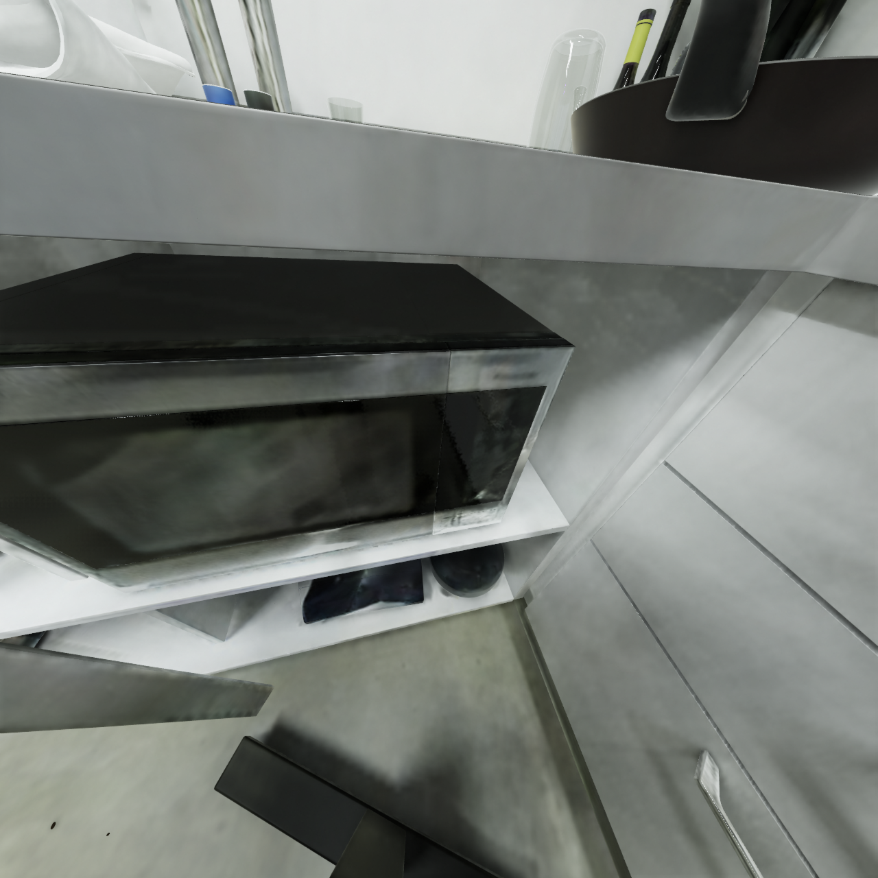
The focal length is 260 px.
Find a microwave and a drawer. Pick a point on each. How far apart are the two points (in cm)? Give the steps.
Microwave: at (153, 427), depth ≈ 19.8 cm
Drawer: at (624, 739), depth ≈ 41.7 cm
Difference in the image plane ≈ 70.1 cm
Depth difference = 41.7 - 19.8 = 21.9 cm
Total distance = sqrt(difference in the image plane^2 + depth difference^2) = sqrt(70.1^2 + 21.9^2) = 73.4 cm
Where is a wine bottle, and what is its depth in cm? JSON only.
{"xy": [641, 24], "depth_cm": 54.8}
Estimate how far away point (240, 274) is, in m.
0.347
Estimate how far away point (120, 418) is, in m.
0.188
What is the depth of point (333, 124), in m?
0.095
